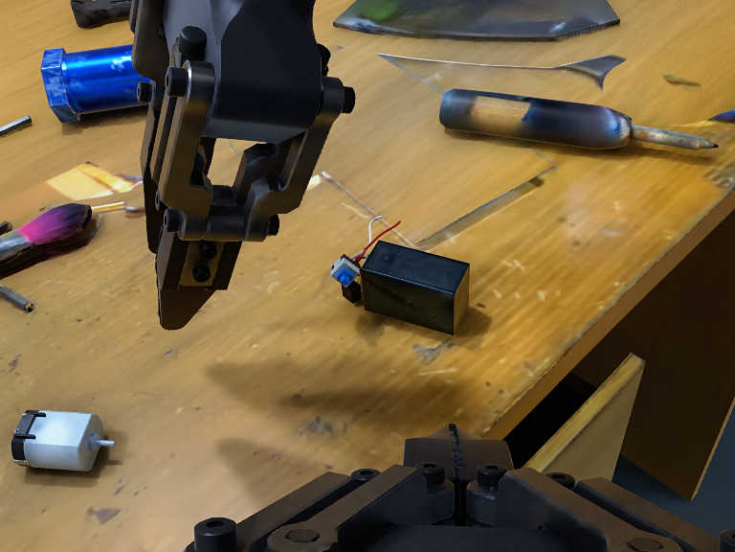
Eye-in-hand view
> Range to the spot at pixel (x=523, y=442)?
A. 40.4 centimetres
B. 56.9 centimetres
A.
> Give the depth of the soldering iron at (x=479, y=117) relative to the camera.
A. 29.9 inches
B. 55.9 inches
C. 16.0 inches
C.
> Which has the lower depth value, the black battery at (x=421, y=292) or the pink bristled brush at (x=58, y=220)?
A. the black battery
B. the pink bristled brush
A.
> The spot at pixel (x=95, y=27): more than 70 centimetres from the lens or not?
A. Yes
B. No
B.
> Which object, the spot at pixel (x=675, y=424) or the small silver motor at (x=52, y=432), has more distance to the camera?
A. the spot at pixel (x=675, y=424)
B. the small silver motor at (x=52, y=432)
A.
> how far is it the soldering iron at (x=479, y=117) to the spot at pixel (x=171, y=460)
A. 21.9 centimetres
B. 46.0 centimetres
A.
